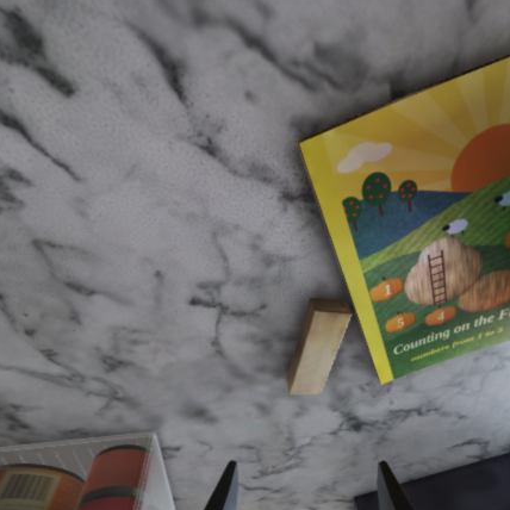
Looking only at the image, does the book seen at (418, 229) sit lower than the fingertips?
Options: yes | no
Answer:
no
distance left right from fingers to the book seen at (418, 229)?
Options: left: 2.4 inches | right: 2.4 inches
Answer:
right: 2.4 inches
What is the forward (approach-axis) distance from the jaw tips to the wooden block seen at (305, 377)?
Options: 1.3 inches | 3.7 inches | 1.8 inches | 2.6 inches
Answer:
3.7 inches
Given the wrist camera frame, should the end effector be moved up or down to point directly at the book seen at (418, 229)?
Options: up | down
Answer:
up
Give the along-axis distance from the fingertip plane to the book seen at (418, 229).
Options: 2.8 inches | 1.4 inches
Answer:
2.8 inches
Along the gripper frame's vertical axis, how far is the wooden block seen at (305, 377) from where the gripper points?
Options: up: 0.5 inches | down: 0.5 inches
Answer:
down: 0.5 inches
